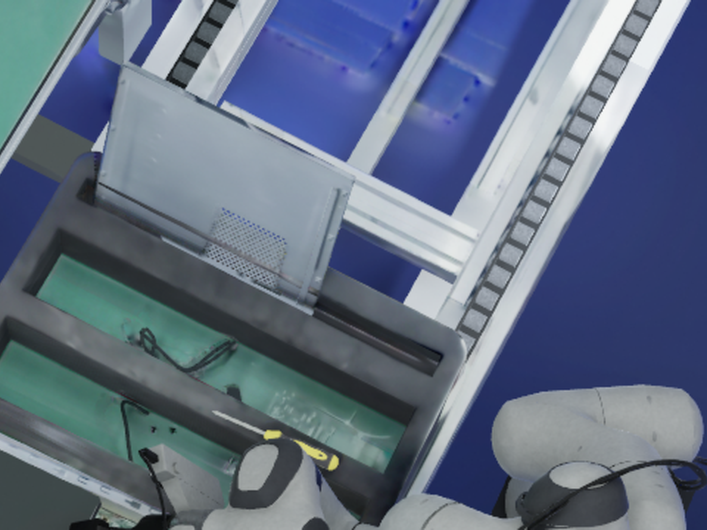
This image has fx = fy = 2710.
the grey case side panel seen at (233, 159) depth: 3.45 meters
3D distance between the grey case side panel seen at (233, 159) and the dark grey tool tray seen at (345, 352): 0.30 meters
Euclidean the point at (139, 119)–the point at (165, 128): 0.04 meters
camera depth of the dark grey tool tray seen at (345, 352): 3.54 meters
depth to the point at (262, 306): 3.56 meters
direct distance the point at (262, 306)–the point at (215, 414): 0.16 meters
